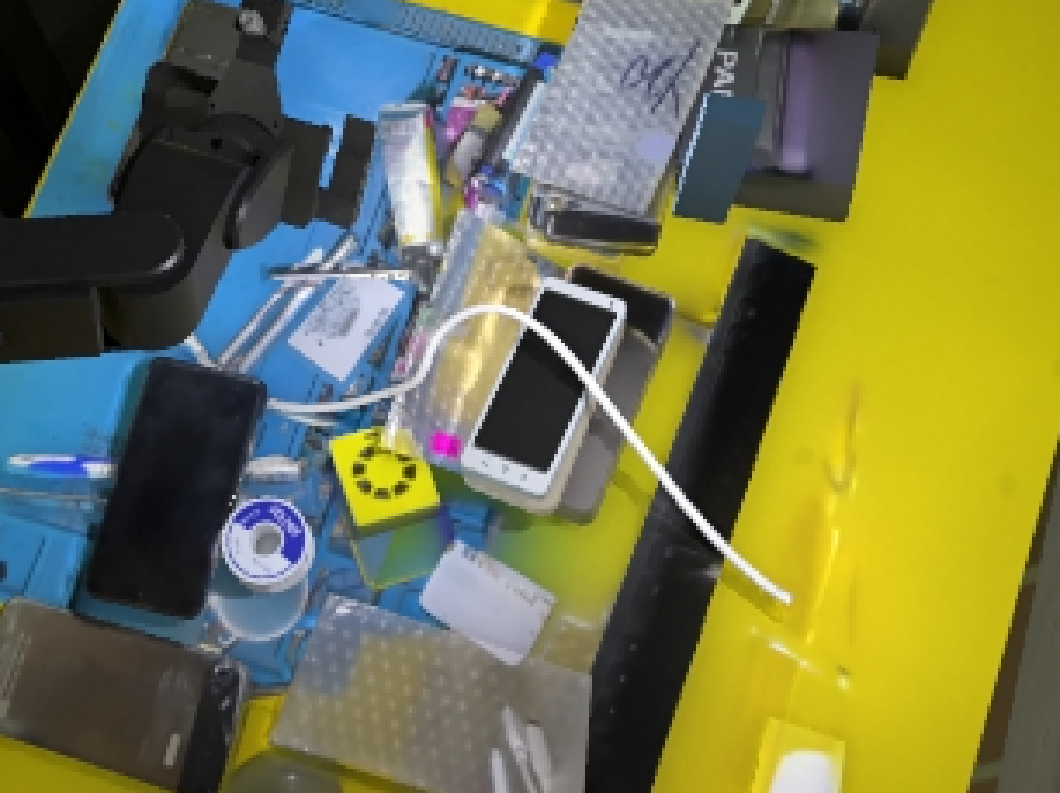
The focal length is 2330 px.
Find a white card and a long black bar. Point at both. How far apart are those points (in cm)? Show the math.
White card: pixel (462, 576), depth ≈ 146.7 cm
Long black bar: pixel (621, 680), depth ≈ 142.2 cm
Gap across the image ≈ 11.2 cm
Depth gap = 146.7 − 142.2 = 4.5 cm
Straight-line distance = √(gap across the image² + depth gap²) = √(11.2² + 4.5²) = 12.1 cm
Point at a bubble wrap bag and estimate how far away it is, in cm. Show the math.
Pixel: (621, 150)
Edge pixels: (562, 52), (691, 107)
Size in the image = √((691 − 562)² + (107 − 52)²) = 140 px
Actual size ≈ 9.4 cm
Distance = focal length × actual size ÷ size in the image = 2330 × 9.4 ÷ 140 = 156.4 cm
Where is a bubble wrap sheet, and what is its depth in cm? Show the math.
Pixel: (500, 732)
Edge pixels: (298, 667), (585, 756)
Size in the image = √((585 − 298)² + (756 − 667)²) = 300 px
Actual size ≈ 18.7 cm
Distance = focal length × actual size ÷ size in the image = 2330 × 18.7 ÷ 300 = 145.2 cm
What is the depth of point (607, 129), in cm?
152.6
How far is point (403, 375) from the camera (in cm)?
148.8
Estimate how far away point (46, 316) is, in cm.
125.0
